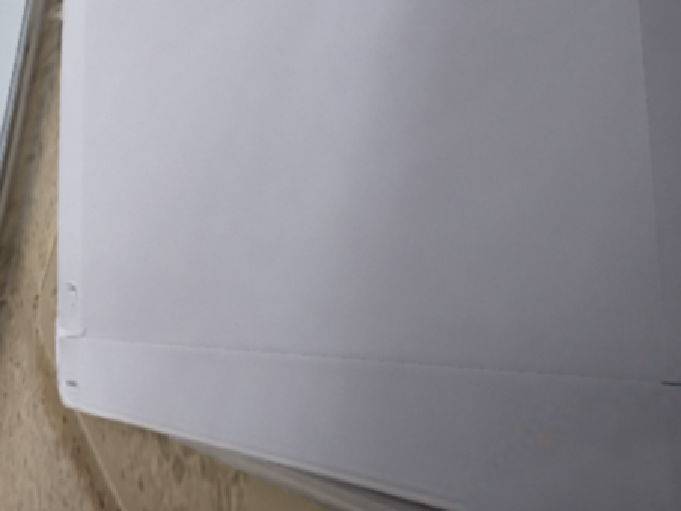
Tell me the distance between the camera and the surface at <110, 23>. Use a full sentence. Relative to the camera, the surface at <110, 23> sits at a depth of 261mm.
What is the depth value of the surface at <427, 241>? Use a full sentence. The surface at <427, 241> has a depth from the camera of 150mm.
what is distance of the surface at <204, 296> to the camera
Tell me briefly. The surface at <204, 296> lies at roughly 209mm from the camera.
